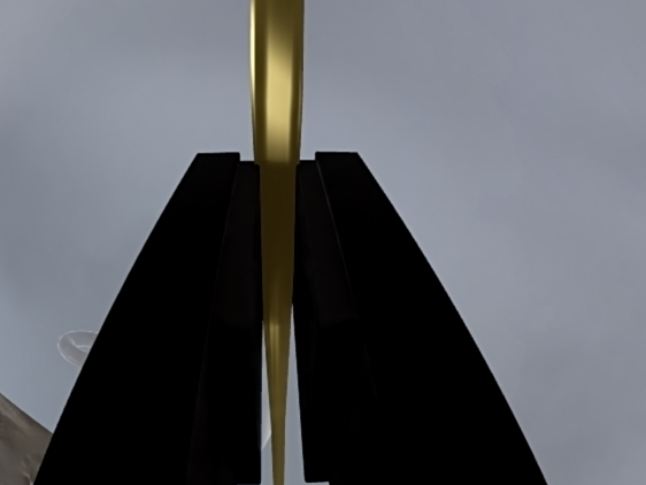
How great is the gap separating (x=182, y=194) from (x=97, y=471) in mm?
35

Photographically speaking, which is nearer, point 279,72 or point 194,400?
point 194,400

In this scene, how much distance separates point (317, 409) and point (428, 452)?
1.7 cm

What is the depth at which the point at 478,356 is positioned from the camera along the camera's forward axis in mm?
27

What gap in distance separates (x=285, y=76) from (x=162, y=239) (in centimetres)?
2.8

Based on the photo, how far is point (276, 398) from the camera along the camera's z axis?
0.081m

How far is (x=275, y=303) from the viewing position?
7.0cm

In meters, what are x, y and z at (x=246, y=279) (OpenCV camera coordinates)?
(-0.006, 0.003, 0.035)

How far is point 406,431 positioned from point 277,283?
0.157ft

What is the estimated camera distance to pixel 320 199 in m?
0.050

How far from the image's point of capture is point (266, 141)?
2.25 inches

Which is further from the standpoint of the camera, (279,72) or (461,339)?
(279,72)

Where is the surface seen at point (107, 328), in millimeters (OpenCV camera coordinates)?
(-15, 6, 27)

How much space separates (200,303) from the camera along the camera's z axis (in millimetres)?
31

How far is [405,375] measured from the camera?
26mm

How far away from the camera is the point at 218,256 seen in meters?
0.037
